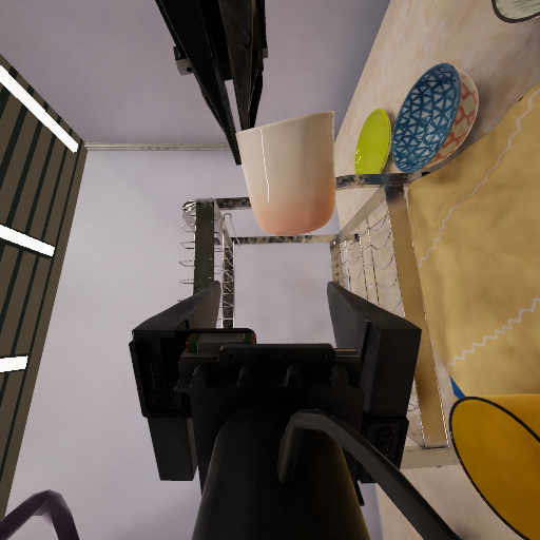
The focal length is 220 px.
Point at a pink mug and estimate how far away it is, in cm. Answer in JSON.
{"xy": [306, 184], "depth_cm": 17.9}
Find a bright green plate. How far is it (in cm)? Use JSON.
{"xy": [365, 160], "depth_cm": 54.8}
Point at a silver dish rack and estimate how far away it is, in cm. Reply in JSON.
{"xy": [429, 450], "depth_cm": 27.2}
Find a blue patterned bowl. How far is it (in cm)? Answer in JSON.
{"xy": [429, 119], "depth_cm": 32.5}
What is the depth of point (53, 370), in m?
0.641
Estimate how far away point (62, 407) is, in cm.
61.6
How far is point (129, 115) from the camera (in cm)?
73.4
